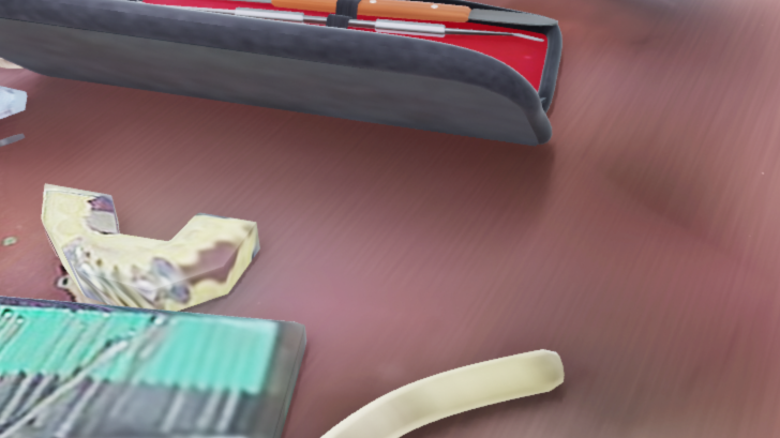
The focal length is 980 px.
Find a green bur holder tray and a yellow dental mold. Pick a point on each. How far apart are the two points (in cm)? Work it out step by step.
Green bur holder tray: at (161, 384), depth ≈ 26.0 cm
Yellow dental mold: at (171, 268), depth ≈ 28.7 cm
Difference in the image plane ≈ 3.3 cm
Depth difference = 28.7 - 26.0 = 2.7 cm
Distance = √(difference in the image plane² + depth difference²) = √(3.3² + 2.7²) = 4.3 cm
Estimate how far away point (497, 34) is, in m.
0.43
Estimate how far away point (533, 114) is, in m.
0.32
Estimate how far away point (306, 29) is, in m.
0.29
